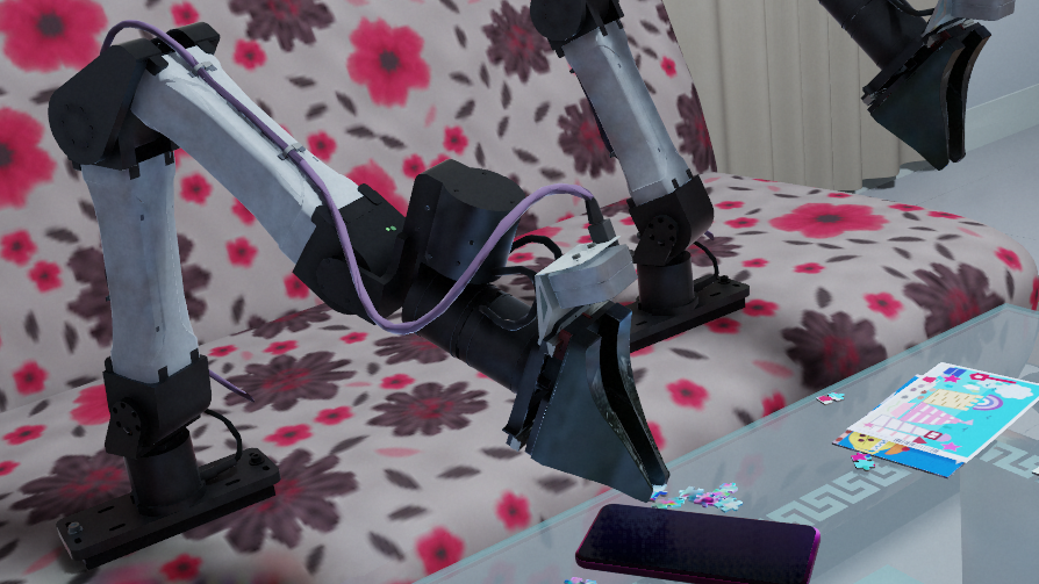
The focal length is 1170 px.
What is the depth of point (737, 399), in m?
1.235
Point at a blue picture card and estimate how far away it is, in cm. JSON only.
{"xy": [909, 455], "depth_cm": 96.0}
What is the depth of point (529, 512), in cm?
110.3
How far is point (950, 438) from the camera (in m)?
0.974
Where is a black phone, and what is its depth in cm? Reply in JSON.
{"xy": [790, 547], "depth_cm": 85.2}
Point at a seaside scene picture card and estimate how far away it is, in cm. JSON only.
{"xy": [982, 399], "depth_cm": 102.6}
